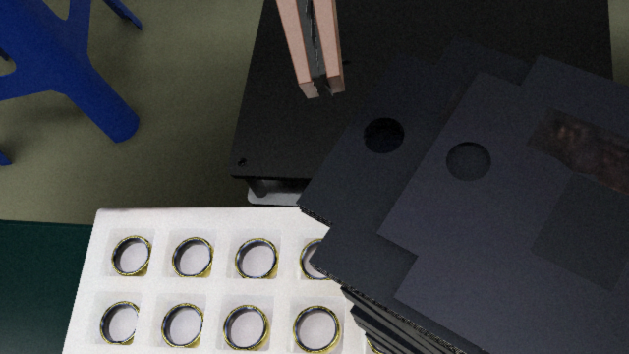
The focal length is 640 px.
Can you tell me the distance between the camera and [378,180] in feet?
0.746

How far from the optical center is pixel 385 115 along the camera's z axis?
0.239m

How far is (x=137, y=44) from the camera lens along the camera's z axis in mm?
1477

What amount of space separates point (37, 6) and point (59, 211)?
423 millimetres

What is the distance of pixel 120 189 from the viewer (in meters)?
1.309

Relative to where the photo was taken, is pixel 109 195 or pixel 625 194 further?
pixel 109 195

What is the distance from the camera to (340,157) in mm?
235

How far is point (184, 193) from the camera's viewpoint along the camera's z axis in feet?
4.177

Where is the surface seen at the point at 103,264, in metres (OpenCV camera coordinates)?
(-0.114, 0.047, 0.345)

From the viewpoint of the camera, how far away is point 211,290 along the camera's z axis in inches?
12.74

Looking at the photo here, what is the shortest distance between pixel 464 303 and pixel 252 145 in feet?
2.135

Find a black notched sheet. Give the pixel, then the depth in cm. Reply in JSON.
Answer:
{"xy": [429, 89], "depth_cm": 24.0}

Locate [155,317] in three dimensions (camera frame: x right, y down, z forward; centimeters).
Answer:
(-8.1, 7.2, 32.6)

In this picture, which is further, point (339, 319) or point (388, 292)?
point (339, 319)

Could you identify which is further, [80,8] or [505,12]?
[80,8]

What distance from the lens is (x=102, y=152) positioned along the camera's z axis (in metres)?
1.359

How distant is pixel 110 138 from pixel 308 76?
4.014ft

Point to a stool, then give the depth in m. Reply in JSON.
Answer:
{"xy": [40, 41], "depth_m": 1.121}

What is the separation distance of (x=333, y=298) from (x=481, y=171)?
0.119 meters
